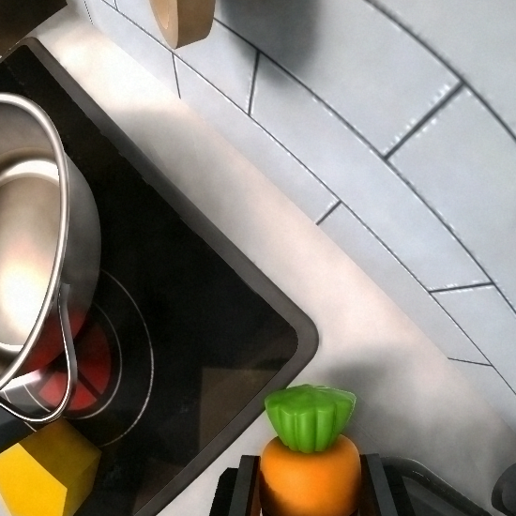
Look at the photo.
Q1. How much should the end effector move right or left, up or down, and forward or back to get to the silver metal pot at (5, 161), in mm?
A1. 158 millimetres left, 129 millimetres up, 43 millimetres forward

